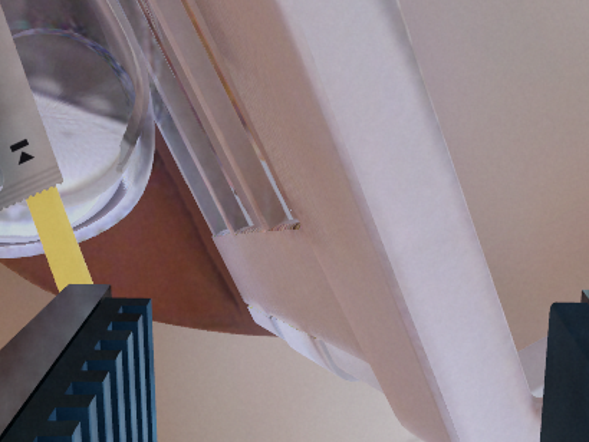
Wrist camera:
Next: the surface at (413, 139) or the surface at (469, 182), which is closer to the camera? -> The surface at (413, 139)
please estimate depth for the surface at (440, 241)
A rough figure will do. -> About 13 centimeters
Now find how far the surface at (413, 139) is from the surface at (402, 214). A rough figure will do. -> About 1 centimeter
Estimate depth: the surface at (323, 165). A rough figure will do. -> About 14 centimeters
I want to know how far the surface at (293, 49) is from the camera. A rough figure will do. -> About 12 centimeters
